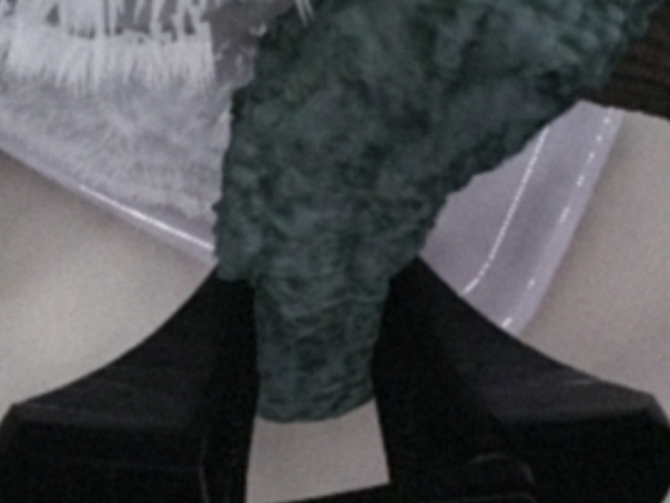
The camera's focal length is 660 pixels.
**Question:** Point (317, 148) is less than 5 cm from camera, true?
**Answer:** No

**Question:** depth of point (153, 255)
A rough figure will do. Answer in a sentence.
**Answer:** Measured from the camera, point (153, 255) is 0.20 m away.

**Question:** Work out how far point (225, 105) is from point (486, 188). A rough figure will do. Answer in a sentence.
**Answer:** distance from point (225, 105) to point (486, 188) is roughly 0.11 m

